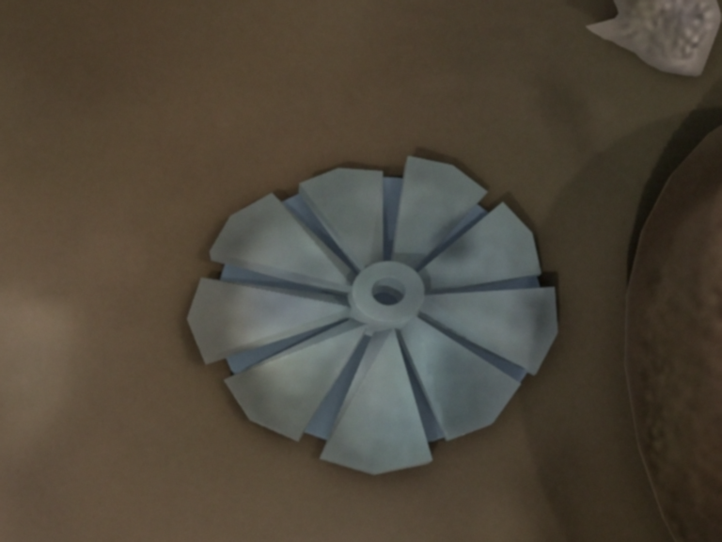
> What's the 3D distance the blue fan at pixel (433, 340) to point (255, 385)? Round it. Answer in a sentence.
The distance is about 5 centimeters.
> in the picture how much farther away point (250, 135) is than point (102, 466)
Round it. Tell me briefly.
Approximately 4 centimeters.
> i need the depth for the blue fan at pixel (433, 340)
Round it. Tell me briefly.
Maybe 24 centimeters.
